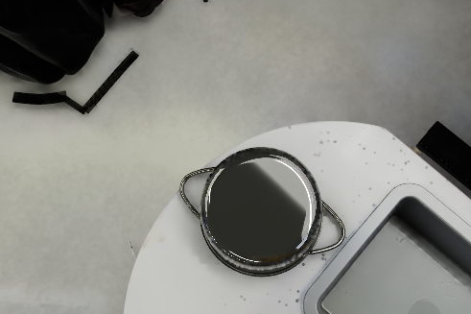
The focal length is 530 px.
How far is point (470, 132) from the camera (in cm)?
116.9
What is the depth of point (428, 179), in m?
0.567
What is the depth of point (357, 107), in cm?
117.5
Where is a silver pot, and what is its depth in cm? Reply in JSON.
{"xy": [259, 216], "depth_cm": 49.4}
